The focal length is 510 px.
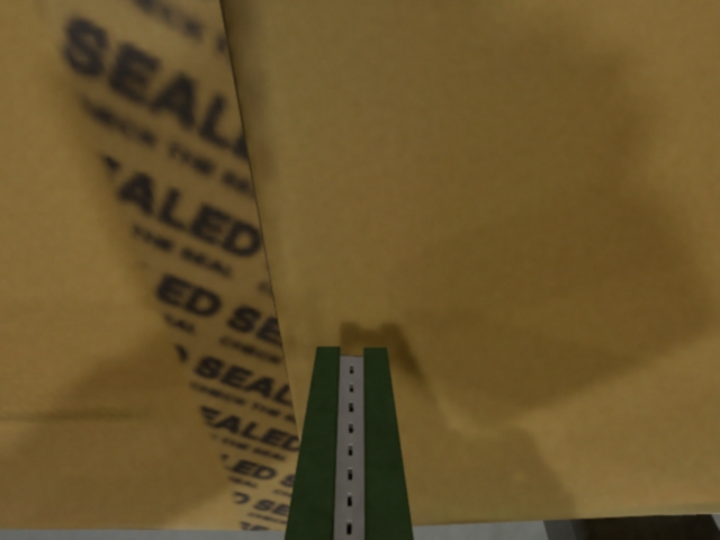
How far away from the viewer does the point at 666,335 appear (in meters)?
0.131

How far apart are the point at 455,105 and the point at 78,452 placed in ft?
0.501

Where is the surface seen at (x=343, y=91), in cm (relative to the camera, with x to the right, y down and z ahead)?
(-0.3, -3.0, 8.7)

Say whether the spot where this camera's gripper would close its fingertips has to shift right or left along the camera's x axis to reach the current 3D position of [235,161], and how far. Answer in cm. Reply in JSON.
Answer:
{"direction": "left", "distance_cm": 2.1}

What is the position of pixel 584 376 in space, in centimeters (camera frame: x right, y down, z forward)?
(6.2, 2.9, 14.1)

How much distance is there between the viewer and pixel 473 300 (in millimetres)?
121

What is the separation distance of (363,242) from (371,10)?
45mm

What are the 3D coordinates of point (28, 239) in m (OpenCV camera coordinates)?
(-0.067, -0.006, 0.104)

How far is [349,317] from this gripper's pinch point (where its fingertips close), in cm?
2.0

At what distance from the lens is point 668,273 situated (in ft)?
0.383

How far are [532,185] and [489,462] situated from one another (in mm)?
108

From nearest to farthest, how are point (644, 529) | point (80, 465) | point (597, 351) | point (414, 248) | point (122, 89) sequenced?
point (122, 89) < point (414, 248) < point (597, 351) < point (80, 465) < point (644, 529)

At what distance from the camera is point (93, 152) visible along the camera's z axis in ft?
0.300

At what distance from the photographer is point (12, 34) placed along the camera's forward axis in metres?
0.078

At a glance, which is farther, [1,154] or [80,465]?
[80,465]

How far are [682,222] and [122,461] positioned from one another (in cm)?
17.0

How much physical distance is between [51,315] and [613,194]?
126 mm

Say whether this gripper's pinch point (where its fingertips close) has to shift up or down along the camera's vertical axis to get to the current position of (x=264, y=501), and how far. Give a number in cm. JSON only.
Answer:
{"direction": "down", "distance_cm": 5.7}

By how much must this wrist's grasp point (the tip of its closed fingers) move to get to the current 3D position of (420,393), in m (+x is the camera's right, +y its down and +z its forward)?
(0.019, 0.009, 0.035)

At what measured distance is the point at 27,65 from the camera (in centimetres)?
8.1

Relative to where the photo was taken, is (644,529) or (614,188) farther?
(644,529)

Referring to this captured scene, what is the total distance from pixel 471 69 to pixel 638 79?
2.9cm

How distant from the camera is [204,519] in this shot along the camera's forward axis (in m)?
0.193

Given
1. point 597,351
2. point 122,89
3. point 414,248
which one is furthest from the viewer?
point 597,351

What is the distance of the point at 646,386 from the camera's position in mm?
145

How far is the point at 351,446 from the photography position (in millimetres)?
88
